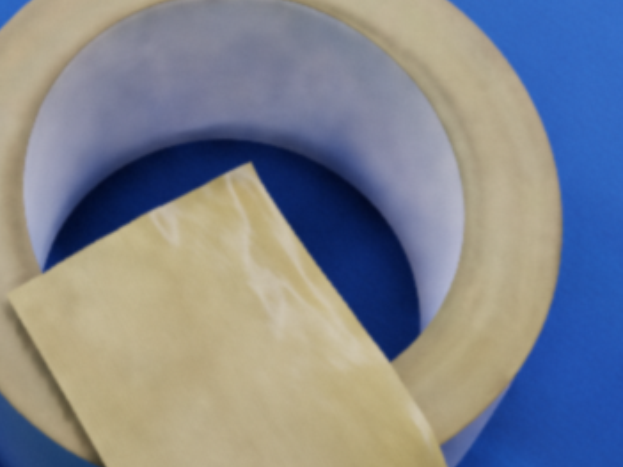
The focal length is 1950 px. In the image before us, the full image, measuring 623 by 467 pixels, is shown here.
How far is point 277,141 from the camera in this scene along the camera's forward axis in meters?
0.400

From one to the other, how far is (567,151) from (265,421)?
119 millimetres

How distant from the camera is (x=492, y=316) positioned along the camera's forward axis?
0.331 metres

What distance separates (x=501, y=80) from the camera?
0.349 m

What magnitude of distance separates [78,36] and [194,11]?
2.3 centimetres

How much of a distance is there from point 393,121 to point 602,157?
62 millimetres

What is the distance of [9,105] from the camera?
1.111 feet

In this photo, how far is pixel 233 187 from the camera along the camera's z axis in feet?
1.096

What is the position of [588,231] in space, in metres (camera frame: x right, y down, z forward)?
(0.056, 0.000, 0.401)

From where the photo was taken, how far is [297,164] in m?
0.401

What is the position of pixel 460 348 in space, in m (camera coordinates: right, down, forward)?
(0.025, 0.019, 0.328)

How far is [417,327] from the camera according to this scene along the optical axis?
38.9 centimetres

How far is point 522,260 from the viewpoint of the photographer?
1.101 feet

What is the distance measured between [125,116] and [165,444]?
0.088 meters

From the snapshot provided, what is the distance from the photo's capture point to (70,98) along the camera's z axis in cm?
35.4

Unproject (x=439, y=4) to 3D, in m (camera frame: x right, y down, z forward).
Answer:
(0.023, -0.041, 0.354)
